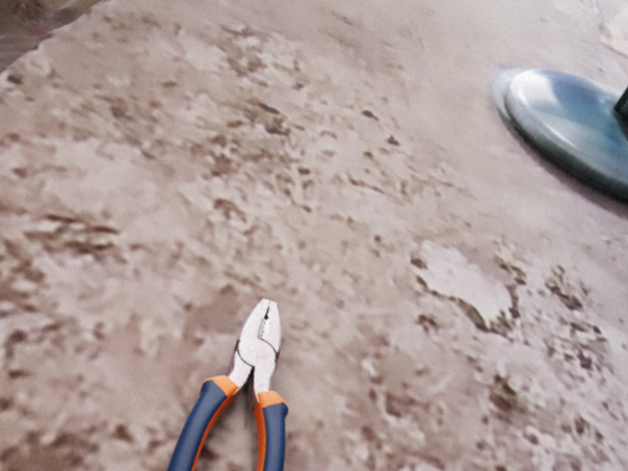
Tell me how far it is between pixel column 496, row 115 and pixel column 371, row 127.
[1] 10.5 cm
[2] 20.1 cm
Answer: 2
Tell me the distance from the viewpoint to pixel column 0, row 407.
[1] 36.4 cm
[2] 13.8 cm
[3] 22.4 cm
Answer: 1
Along the viewing direction, how far away is pixel column 51, row 85?
[1] 98.8 cm
[2] 21.5 cm
[3] 59.5 cm
[4] 35.8 cm
Answer: 3
Can you tell if pixel column 184, row 106 is more than 40 cm away from the camera?
[1] No
[2] Yes
Answer: 2
From this vantage point, how far off is pixel column 565, row 253?
[1] 121.6 cm
[2] 65.8 cm
Answer: 2
Less than 32 cm between the lens and pixel column 371, row 127?
[1] No
[2] Yes
Answer: 1
Estimate the camera's range to pixel column 187, row 355.
[1] 5.3 cm
[2] 21.4 cm
[3] 10.7 cm
[4] 42.8 cm
Answer: 4
